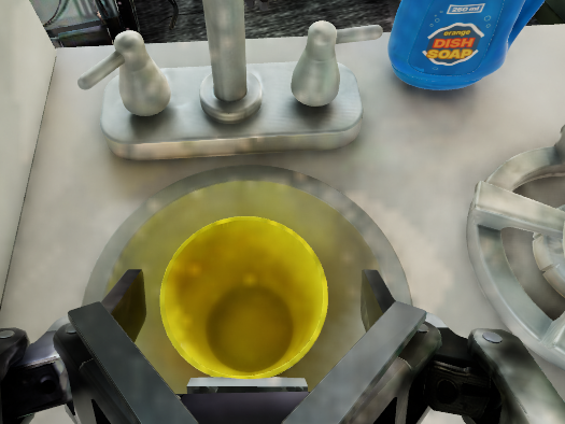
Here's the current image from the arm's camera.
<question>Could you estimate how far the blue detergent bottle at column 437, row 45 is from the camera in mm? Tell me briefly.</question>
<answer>Close to 257 millimetres.</answer>
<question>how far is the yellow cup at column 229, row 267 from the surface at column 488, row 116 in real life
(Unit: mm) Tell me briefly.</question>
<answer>Around 188 millimetres, point to point.</answer>
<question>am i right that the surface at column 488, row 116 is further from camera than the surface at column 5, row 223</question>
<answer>yes</answer>
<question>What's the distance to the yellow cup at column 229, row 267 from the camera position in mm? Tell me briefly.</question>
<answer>Somewhere near 260 millimetres.</answer>
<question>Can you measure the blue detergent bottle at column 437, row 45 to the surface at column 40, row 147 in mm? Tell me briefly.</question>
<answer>Estimated: 243 millimetres.</answer>
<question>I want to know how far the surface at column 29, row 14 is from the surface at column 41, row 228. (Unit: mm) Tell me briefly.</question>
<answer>Looks like 135 millimetres.</answer>
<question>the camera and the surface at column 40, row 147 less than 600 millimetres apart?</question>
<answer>yes</answer>
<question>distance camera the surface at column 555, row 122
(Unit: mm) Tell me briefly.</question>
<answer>286 millimetres from the camera.</answer>
